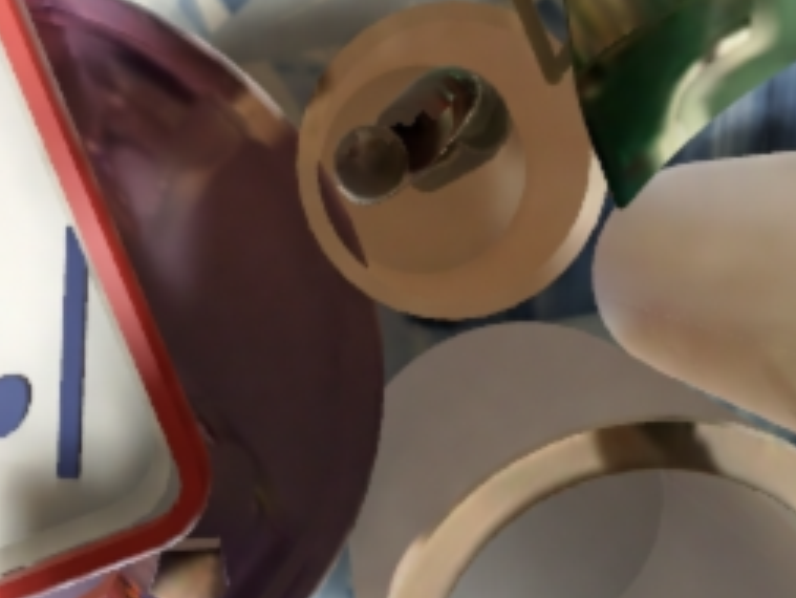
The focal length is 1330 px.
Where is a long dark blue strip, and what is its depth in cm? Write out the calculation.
Location: (70, 467)
Edges: (68, 478), (77, 239)
Size in the image = √((77 - 68)² + (478 - 239)²) = 239 px
Actual size ≈ 4.9 cm
Distance = focal length · actual size / size in the image = 1330 · 4.9 / 239 = 27.3 cm
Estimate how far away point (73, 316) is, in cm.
27.1
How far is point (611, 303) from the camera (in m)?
0.35
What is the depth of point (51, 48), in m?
0.29
